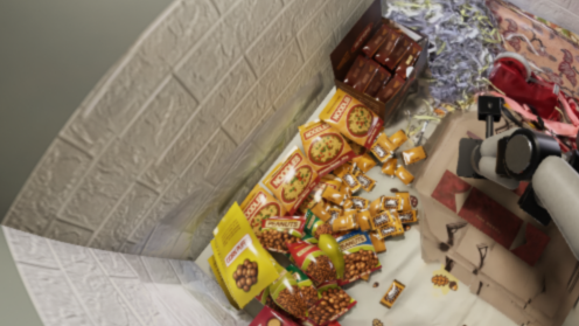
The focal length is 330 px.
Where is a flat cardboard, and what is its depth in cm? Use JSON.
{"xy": [555, 269], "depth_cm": 43.3}
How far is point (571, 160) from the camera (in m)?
0.293
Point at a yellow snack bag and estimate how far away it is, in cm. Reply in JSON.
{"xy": [238, 245], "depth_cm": 57.0}
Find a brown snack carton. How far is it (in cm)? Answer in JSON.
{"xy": [350, 43], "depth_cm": 65.1}
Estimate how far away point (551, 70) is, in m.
0.584
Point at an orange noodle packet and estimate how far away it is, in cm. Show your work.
Position in the image: (361, 122)
Edges: (328, 102), (376, 135)
Size in pixels = √((376 - 328)² + (135 - 102)²) = 58 px
True size ≈ 12.5 cm
Distance from the camera = focal length · true size / size in pixels = 330 · 12.5 / 58 = 71.1 cm
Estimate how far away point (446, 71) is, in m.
0.670
